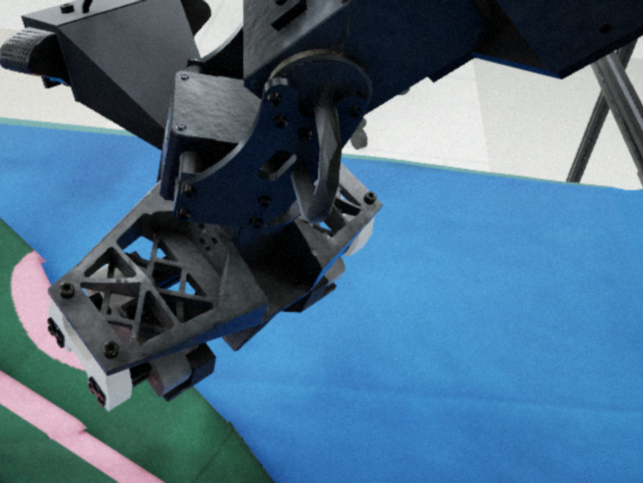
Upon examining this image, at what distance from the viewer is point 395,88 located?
0.606ft

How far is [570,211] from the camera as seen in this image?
557mm

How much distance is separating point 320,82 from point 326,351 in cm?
27.3

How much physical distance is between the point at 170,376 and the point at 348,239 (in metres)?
0.093

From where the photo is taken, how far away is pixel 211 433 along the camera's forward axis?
370 mm

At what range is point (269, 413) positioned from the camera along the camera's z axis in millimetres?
389

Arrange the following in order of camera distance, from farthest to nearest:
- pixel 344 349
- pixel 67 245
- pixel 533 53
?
pixel 67 245, pixel 344 349, pixel 533 53

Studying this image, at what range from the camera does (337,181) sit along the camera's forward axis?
0.571 feet

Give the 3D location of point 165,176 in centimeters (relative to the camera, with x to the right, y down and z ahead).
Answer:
(-5.2, -2.2, 22.3)

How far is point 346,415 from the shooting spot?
0.392 metres

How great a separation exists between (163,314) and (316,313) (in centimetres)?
20.9

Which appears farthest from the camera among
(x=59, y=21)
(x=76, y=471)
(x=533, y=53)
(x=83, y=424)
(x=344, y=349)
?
(x=344, y=349)

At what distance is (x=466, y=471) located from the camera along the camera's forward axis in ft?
1.221

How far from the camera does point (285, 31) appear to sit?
174mm

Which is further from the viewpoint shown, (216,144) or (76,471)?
(76,471)

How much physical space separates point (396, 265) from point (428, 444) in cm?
14.6

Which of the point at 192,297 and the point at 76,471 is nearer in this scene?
the point at 192,297

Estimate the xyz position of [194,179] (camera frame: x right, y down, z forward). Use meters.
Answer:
(-0.039, -0.019, 0.205)

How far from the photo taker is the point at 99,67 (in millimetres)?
253

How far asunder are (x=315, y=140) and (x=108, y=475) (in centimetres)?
21.5

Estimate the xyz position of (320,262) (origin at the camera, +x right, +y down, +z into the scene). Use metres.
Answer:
(0.000, 0.008, 0.271)

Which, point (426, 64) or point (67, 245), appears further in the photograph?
point (67, 245)

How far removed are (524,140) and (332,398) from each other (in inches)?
70.61
